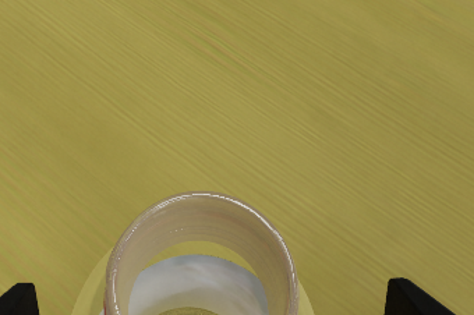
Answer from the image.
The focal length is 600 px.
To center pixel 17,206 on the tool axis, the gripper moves 9.7 cm to the left and 11.5 cm down.
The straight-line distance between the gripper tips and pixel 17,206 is 23.9 cm.
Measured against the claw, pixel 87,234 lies left.
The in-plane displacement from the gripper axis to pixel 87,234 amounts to 5.8 cm to the left and 12.3 cm down.
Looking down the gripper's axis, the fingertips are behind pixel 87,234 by 17.3 cm.
